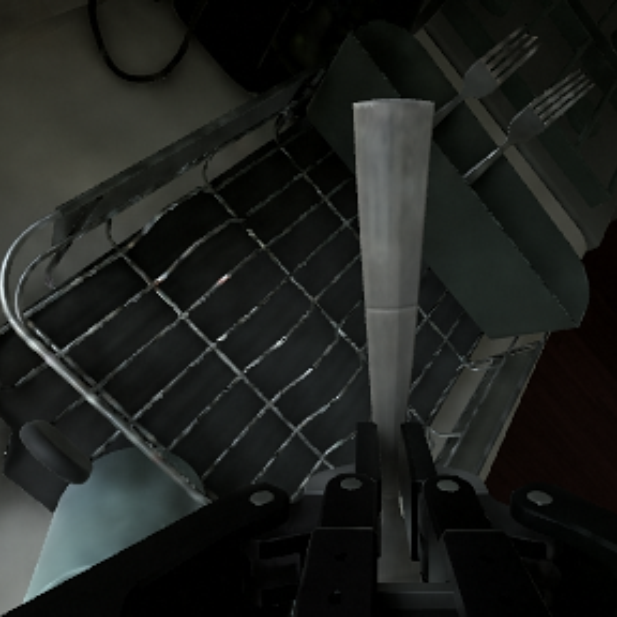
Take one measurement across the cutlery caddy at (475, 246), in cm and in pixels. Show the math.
Actual size: about 11.7 cm
Opposite edges: (437, 275), (537, 200)
Size in pixels = sqrt((537 - 437)^2 + (275 - 200)^2) = 125 px
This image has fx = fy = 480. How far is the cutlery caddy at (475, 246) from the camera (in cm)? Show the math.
Distance = focal length * actual size / size in pixels = 480 * 11.7 / 125 = 44.9 cm
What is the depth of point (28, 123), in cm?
37.1
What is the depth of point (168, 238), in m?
0.377
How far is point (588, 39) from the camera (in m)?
0.874
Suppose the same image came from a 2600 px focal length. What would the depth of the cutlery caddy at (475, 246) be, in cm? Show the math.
Distance = focal length * actual size / size in pixels = 2600 * 11.7 / 125 = 243.4 cm
